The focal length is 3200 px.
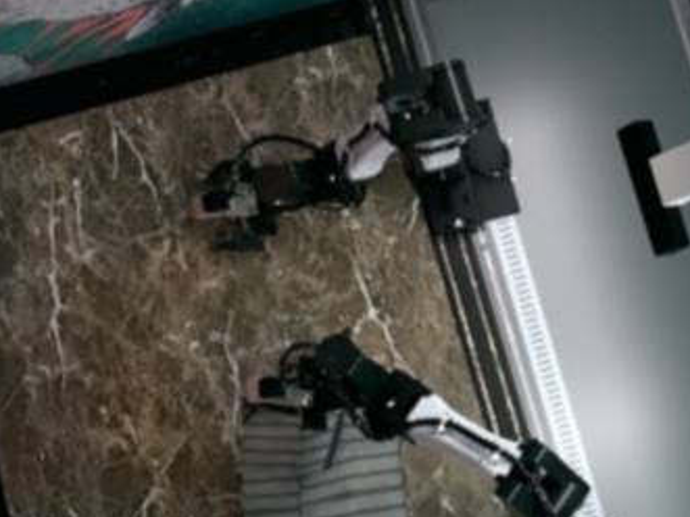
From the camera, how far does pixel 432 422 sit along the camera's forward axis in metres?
4.286

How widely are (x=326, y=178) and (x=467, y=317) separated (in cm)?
32.3

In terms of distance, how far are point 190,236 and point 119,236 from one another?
10.5 cm

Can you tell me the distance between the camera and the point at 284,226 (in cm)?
475.9

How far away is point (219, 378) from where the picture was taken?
4.702 metres

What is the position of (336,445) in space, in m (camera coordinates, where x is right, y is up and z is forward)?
(-0.012, -0.269, 4.612)

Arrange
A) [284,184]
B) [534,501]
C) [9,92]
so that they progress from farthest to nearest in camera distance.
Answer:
[9,92] → [284,184] → [534,501]

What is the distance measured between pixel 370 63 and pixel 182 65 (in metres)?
0.283

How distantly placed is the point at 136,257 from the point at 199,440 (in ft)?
0.956

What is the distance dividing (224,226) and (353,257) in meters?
0.198

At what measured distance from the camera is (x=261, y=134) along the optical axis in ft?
15.719

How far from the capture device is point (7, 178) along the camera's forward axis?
15.635ft

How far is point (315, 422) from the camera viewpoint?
443.9 cm

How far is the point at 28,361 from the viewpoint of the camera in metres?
4.701

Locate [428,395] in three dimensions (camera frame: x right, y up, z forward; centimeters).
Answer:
(11.3, -18.4, 432.1)

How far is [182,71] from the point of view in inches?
190.30

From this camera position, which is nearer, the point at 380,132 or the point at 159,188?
the point at 380,132

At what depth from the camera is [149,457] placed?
4.671 metres

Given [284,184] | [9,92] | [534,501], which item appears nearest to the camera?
[534,501]

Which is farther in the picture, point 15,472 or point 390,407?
point 15,472

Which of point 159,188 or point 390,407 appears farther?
point 159,188

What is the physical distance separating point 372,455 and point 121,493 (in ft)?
1.209

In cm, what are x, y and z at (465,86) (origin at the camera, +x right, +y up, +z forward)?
(16.5, 23.5, 438.2)
